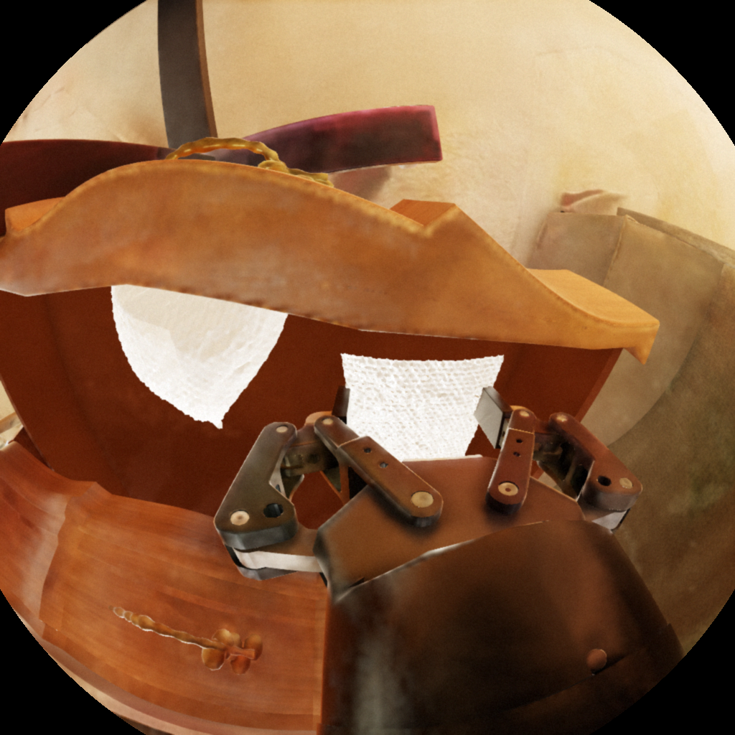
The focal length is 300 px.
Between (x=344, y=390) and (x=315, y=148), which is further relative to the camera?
(x=315, y=148)

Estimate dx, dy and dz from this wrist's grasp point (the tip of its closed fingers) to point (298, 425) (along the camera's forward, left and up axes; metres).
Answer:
(0.042, 0.078, -0.028)

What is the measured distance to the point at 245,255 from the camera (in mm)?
73

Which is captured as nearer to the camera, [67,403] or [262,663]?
[262,663]

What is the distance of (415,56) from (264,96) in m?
0.24

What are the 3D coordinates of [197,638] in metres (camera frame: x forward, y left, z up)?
(0.076, 0.076, -0.121)

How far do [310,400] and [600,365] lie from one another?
0.593ft

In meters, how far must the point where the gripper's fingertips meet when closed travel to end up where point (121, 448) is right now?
0.30

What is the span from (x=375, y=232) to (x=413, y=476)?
6.9 cm

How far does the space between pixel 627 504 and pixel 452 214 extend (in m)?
0.11

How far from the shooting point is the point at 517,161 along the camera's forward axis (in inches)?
14.58

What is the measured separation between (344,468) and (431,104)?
1.670 ft

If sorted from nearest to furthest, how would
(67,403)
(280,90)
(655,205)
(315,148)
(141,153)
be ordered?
(141,153)
(67,403)
(315,148)
(280,90)
(655,205)

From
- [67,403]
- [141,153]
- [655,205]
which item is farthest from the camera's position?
[655,205]

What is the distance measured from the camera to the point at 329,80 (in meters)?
0.30

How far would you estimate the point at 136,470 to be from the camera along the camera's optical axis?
24.9cm

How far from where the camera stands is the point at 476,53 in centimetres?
26.1

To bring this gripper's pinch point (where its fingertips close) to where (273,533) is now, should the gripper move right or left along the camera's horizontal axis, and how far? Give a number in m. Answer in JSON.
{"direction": "left", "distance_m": 0.052}

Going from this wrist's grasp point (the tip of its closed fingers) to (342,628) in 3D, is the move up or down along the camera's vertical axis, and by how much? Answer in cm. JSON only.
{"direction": "down", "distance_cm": 3.2}

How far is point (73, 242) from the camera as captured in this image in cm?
6.1

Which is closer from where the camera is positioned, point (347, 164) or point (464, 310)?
point (464, 310)

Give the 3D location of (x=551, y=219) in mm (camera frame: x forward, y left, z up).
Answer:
(406, -325, 261)

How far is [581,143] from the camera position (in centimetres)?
33.4

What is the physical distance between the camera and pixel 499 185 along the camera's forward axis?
15.61 inches

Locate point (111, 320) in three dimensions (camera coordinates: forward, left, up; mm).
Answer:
(158, 187, 34)

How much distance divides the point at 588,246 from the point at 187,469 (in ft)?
1.98

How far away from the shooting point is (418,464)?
0.312 feet
